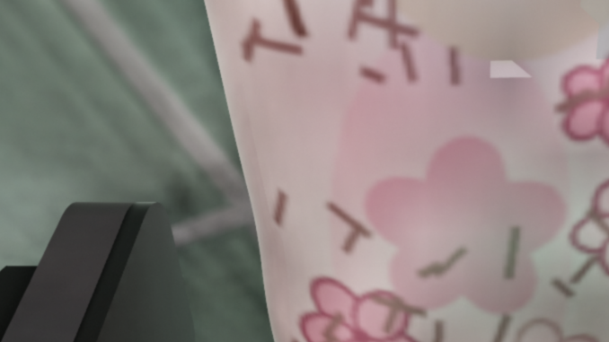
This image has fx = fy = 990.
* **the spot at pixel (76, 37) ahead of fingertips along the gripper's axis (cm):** 1.5
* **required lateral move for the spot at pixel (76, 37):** left
